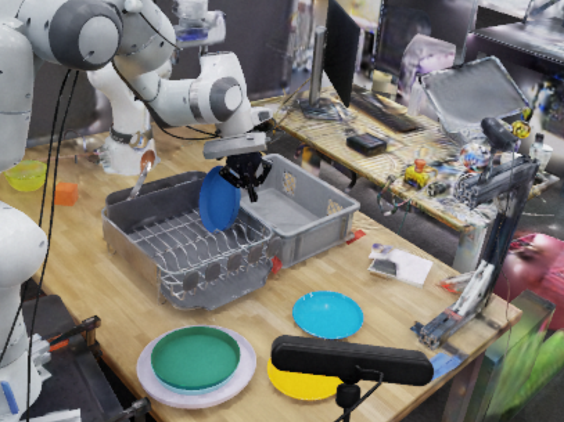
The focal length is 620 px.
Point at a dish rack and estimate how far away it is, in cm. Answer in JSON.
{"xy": [214, 263], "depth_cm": 142.9}
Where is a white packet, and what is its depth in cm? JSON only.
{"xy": [405, 267], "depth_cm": 173.6}
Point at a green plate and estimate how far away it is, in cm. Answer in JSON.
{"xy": [183, 370], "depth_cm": 129.0}
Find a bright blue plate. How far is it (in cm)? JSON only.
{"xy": [309, 314], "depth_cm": 152.5}
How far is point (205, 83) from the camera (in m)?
1.229
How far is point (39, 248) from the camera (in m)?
0.872
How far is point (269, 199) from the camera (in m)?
1.984
